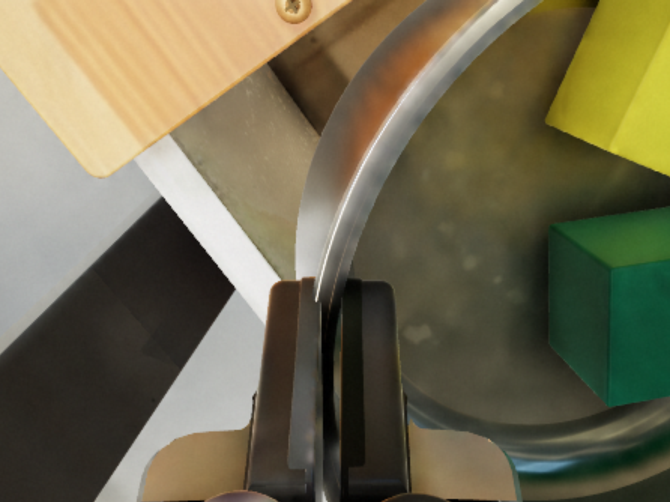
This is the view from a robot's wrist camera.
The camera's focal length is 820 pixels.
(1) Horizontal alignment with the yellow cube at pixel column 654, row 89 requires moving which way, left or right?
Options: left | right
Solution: right
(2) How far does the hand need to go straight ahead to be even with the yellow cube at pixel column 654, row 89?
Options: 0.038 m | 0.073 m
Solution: 0.038 m
